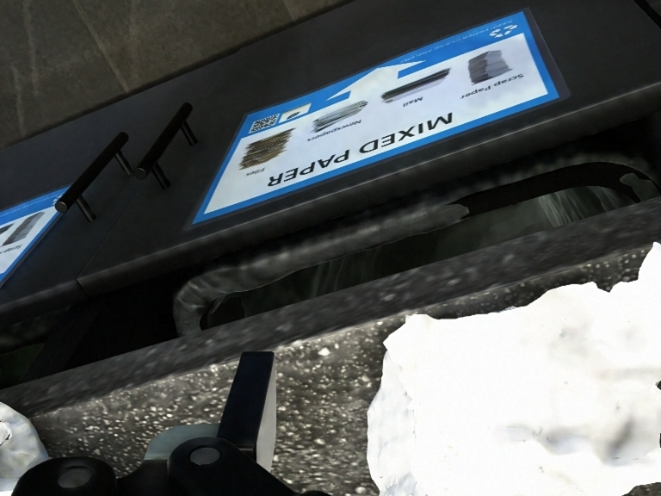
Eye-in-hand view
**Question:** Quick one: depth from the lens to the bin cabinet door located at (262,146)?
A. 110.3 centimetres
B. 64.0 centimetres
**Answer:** B. 64.0 centimetres

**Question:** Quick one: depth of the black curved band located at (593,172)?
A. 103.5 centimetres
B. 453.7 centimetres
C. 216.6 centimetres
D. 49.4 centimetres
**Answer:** D. 49.4 centimetres

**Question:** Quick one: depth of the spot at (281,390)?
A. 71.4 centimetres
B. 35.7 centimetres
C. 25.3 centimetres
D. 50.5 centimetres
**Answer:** B. 35.7 centimetres

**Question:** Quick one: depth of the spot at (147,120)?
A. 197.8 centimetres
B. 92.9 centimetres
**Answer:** B. 92.9 centimetres

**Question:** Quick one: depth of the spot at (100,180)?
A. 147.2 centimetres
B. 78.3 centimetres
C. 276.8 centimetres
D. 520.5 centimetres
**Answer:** B. 78.3 centimetres

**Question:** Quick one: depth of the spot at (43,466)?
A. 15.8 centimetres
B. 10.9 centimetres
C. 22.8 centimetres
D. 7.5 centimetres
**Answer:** B. 10.9 centimetres

